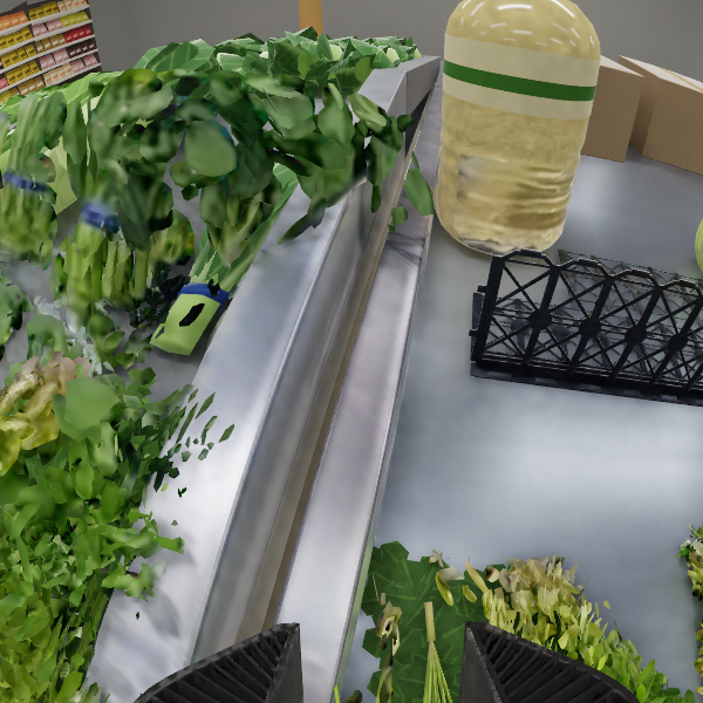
Depth-wise, how much farther is the oil bottle located at (550, 65) than the cilantro plant located at (532, 588)? Report lengths in centimetres. Spell it out.
eight centimetres
Can you estimate how far the black plastic lattice divider located at (567, 376) is from the oil bottle located at (550, 65)? Report lengths in centimetres. Spell it out.
twenty-nine centimetres
What margin of depth does the surface at (461, 183) have over the surface at (405, 676)? Report lengths in centimetres. Spell it out.
twenty-three centimetres
For my depth test, please say which of the surface at (507, 258) and the black plastic lattice divider located at (567, 376) is the farther object.
the black plastic lattice divider located at (567, 376)
Along the viewing direction, how far away is the surface at (244, 215)? Report lengths in centimetres. Spell it out.
thirty-one centimetres
Range to the surface at (574, 7)? Report lengths in centimetres. Spell it out.
twenty-eight centimetres
The surface at (239, 362) closer than 60 centimetres to the lens?
yep
